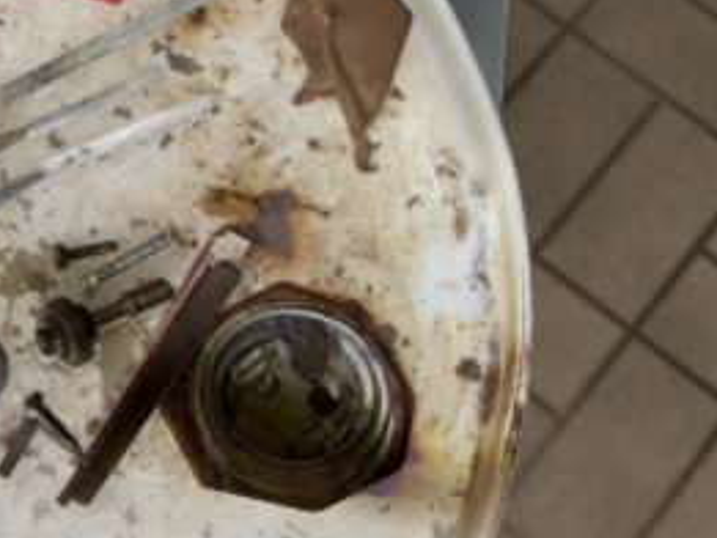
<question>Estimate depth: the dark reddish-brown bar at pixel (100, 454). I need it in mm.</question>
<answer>628</answer>
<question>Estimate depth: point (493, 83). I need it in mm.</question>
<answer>1520</answer>
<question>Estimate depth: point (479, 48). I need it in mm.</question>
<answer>1521</answer>
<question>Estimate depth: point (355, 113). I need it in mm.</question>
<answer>706</answer>
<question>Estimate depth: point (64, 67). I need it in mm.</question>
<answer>687</answer>
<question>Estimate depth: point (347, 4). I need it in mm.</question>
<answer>723</answer>
